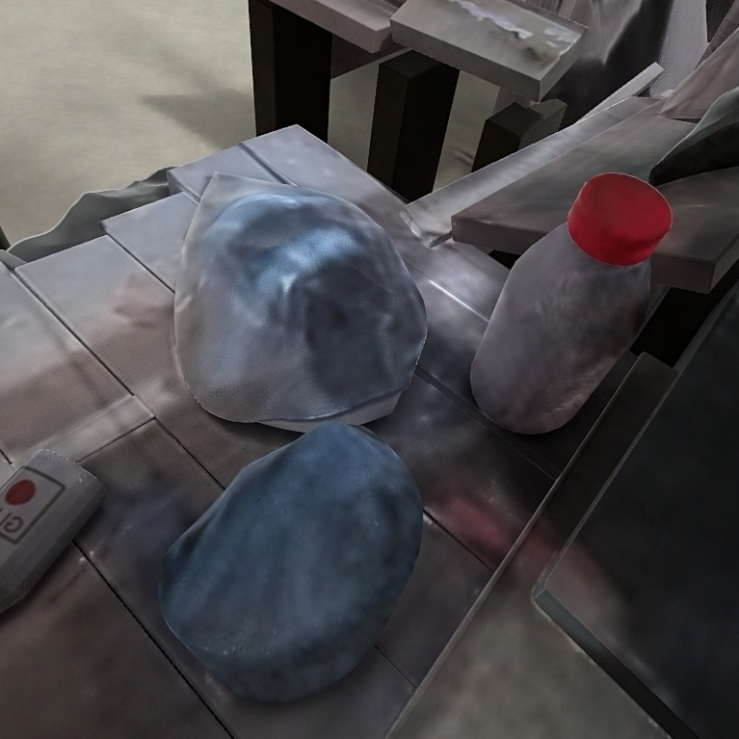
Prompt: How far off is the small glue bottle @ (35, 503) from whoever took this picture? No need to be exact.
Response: 19cm

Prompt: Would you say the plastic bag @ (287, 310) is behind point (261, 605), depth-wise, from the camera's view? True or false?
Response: true

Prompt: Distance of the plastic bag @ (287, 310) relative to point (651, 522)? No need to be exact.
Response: 17cm

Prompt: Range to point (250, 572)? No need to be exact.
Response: 15cm

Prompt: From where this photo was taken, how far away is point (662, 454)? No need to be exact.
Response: 23cm

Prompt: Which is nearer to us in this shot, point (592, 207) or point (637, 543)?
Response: point (592, 207)

